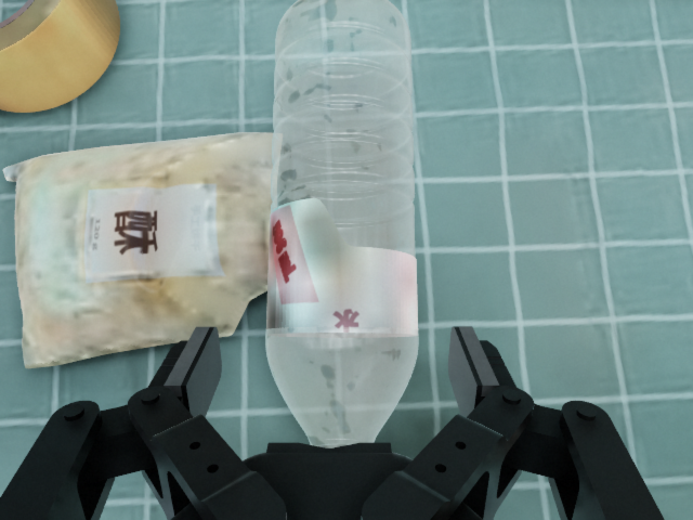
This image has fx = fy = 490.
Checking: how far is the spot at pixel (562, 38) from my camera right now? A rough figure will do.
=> It's roughly 28 centimeters from the lens.
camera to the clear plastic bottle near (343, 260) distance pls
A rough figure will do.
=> It's 19 centimeters away.
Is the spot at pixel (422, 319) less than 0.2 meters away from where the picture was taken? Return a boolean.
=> False
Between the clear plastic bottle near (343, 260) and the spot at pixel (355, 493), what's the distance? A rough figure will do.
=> The distance is about 9 centimeters.
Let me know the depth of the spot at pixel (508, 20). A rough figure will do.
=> Somewhere near 28 centimeters.
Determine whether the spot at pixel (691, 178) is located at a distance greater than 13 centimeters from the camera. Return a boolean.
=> True
